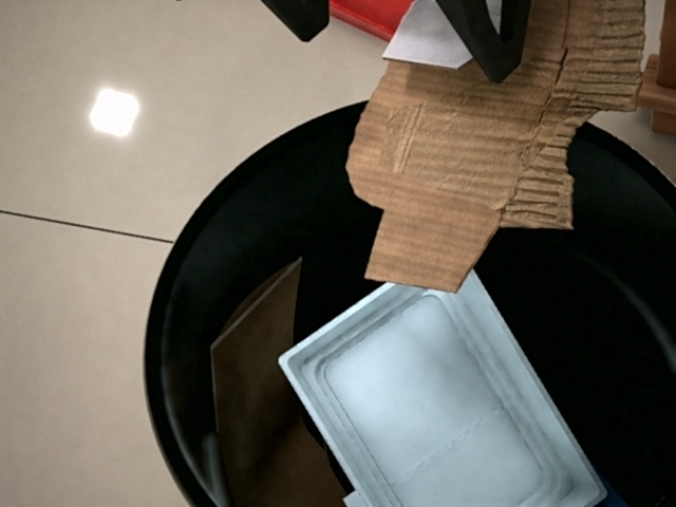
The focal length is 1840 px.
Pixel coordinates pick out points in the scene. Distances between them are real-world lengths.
the spot at [413, 76]–the spot at [255, 436] distance ... 0.338m
viewer distance to the spot at [413, 76] ... 0.696m
Euclidean distance the spot at [167, 330] to the spot at [242, 505] ... 0.137m
the spot at [52, 59]–the spot at [520, 288] distance ... 0.433m
